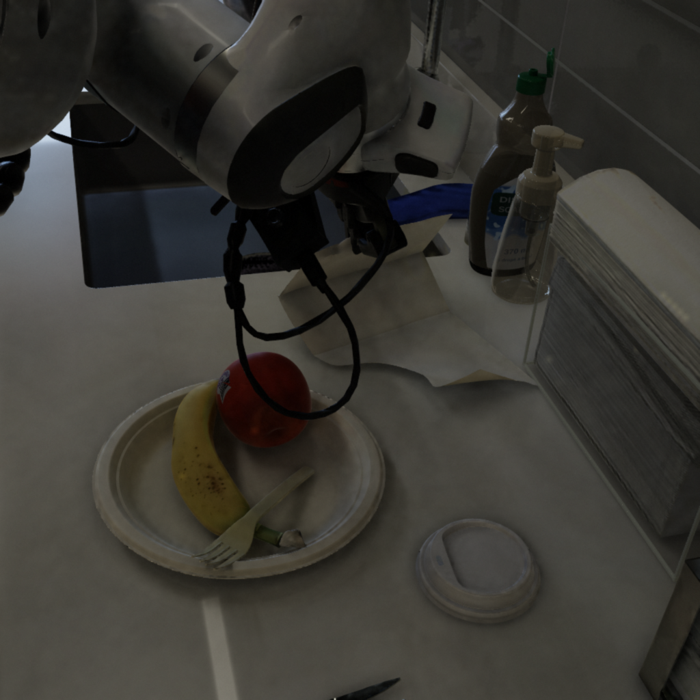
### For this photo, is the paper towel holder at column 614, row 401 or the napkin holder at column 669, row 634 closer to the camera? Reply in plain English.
I'd say the napkin holder.

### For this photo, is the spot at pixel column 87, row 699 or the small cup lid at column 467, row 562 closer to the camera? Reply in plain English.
I'd say the spot at pixel column 87, row 699.

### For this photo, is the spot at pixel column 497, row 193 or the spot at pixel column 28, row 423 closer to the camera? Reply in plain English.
I'd say the spot at pixel column 28, row 423.

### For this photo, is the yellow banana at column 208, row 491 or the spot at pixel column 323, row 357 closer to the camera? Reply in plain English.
I'd say the yellow banana at column 208, row 491.

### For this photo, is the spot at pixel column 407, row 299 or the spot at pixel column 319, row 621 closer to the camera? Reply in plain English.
I'd say the spot at pixel column 319, row 621.

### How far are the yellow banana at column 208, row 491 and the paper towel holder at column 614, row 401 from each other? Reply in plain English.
323mm

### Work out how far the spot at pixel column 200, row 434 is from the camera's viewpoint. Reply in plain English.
Maybe 743mm.

